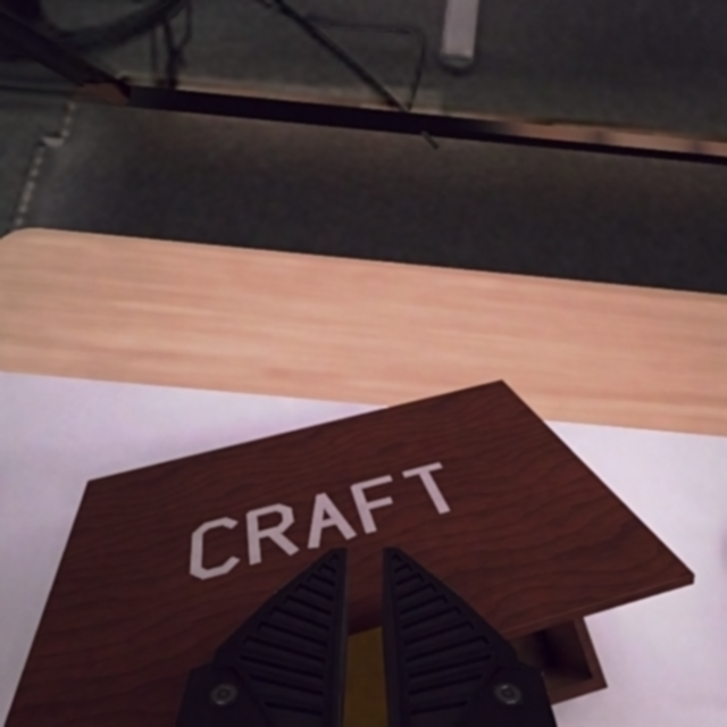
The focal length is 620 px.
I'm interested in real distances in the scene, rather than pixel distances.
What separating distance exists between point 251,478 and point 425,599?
0.416 ft

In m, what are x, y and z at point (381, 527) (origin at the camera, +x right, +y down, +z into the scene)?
(0.006, 0.057, 0.214)

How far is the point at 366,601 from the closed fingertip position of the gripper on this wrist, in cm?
2.4

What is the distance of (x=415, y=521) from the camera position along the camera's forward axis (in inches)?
8.40

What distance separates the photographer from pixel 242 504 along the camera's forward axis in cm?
23.7

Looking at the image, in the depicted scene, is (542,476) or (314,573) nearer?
(314,573)

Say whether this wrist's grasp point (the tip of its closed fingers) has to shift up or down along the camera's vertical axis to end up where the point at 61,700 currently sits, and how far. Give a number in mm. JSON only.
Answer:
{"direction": "down", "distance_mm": 32}

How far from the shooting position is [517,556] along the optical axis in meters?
0.192

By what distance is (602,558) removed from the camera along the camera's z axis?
0.186m

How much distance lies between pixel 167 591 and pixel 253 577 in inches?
1.13

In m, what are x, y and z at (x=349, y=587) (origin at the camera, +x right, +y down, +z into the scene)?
(-0.004, 0.069, 0.191)

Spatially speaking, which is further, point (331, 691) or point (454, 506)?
point (454, 506)

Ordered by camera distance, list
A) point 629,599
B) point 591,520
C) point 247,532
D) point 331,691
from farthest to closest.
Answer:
point 247,532, point 591,520, point 629,599, point 331,691

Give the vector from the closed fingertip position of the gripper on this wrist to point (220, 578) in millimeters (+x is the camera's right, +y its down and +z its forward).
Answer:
(-47, 10, 40)

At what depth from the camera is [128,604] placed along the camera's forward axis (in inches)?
7.83

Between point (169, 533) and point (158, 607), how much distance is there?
0.119ft

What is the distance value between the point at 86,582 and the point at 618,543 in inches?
6.91

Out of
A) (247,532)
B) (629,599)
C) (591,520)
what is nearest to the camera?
(629,599)

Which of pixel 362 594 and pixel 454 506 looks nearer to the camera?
pixel 362 594

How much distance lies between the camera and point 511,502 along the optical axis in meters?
0.215

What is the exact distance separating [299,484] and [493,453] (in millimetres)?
77

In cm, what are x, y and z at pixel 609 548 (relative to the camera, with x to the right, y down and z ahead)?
(7.5, 5.6, 18.9)

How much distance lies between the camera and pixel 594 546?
190 mm

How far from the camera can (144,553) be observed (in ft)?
0.723

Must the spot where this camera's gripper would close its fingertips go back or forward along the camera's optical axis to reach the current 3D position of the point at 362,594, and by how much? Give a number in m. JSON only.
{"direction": "forward", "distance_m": 0.024}

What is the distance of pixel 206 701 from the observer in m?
0.114
